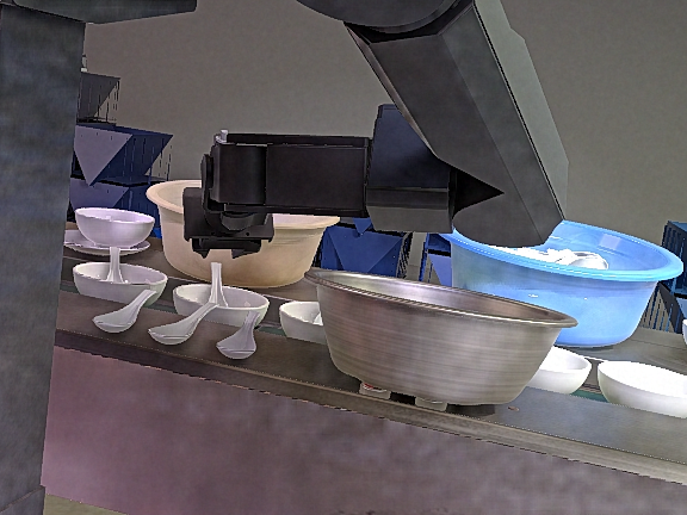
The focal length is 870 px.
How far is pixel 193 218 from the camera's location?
986 mm

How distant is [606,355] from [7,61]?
0.874 meters

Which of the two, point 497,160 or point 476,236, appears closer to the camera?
point 497,160

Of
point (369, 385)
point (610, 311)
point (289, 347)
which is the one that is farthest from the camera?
point (610, 311)

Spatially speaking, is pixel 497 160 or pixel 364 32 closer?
pixel 364 32

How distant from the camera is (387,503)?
96.9cm

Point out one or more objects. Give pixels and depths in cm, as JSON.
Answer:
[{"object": "silver metal bowl", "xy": [488, 359], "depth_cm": 74.1}, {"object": "white spoon", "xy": [184, 327], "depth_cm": 91.2}]

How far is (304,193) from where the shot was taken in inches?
32.95

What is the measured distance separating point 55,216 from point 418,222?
398mm

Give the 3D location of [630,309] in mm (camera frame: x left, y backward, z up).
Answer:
(-365, -1120, -66)

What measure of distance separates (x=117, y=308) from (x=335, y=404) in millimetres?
335

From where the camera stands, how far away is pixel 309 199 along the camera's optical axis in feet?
2.744

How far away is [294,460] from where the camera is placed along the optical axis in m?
0.985

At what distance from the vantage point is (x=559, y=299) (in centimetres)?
108.8

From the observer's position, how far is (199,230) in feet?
3.219

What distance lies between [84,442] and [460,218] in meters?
0.542

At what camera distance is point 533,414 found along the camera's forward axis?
2.727ft

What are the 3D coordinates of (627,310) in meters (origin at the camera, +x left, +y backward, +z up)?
(-0.362, -1.118, -0.068)
